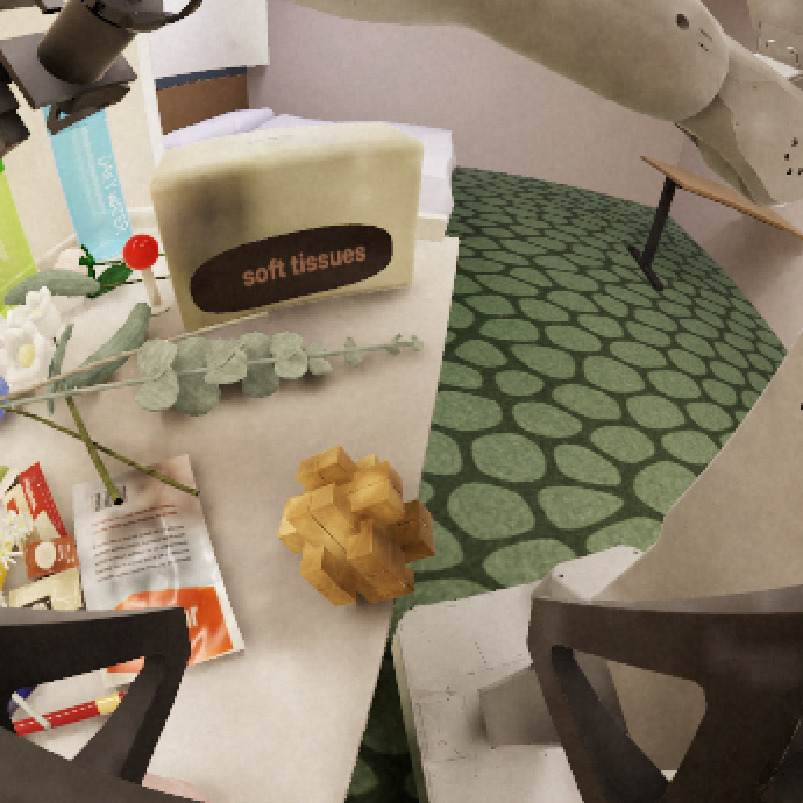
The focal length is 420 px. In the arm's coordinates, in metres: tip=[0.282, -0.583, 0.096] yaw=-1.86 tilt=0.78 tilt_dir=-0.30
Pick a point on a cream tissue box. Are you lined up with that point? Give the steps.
Cream tissue box: pixel (334, 210)
Where the gripper would land, going straight down: (360, 676)
Error right in the image ≈ -0.021 m
Error up in the image ≈ 0.263 m
Image right, in the arm's axes = (cos(yaw), sin(yaw)) = (cos(-1.86), sin(-1.86)) = (-0.285, -0.958)
Image up, in the arm's axes = (-sin(yaw), cos(yaw)) = (0.958, -0.285)
Move = error right · image right + error up · image up = -0.021 · (-0.285, -0.958) + 0.263 · (0.958, -0.285) = (0.258, -0.055) m
New position = tip + move = (0.282, -0.583) + (0.258, -0.055) = (0.540, -0.638) m
Length of the move = √(0.258² + (-0.055)²) = 0.264 m
Lined up (within 0.02 m)? 0.264 ≥ 0.02, so no
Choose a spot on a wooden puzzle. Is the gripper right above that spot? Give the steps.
Wooden puzzle: pixel (357, 527)
Where the gripper would land, going straight down: (360, 676)
Error right in the image ≈ -0.001 m
Error up in the image ≈ 0.046 m
Image right, in the arm's axes = (cos(yaw), sin(yaw)) = (cos(-1.86), sin(-1.86)) = (-0.285, -0.958)
Image up, in the arm's axes = (-sin(yaw), cos(yaw)) = (0.958, -0.285)
Move = error right · image right + error up · image up = -0.001 · (-0.285, -0.958) + 0.046 · (0.958, -0.285) = (0.044, -0.012) m
New position = tip + move = (0.282, -0.583) + (0.044, -0.012) = (0.326, -0.595) m
Length of the move = √(0.044² + (-0.012)²) = 0.046 m
Lined up (within 0.02 m)? 0.046 ≥ 0.02, so no
